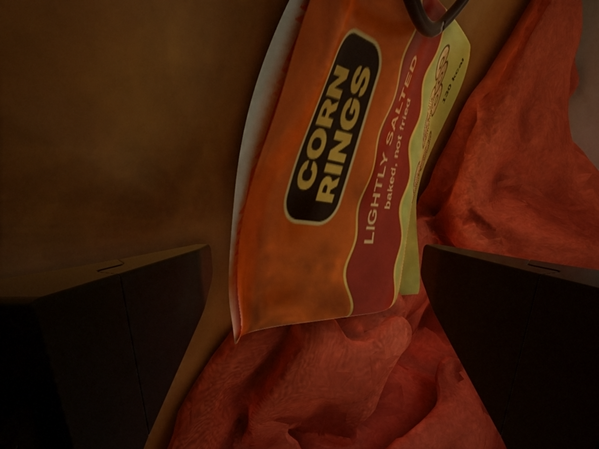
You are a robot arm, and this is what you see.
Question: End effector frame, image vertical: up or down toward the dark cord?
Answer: up

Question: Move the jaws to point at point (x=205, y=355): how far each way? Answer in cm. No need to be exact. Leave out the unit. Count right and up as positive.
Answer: -4, -6

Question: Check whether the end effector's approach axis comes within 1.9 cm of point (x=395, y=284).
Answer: no

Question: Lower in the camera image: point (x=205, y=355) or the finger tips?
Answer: point (x=205, y=355)

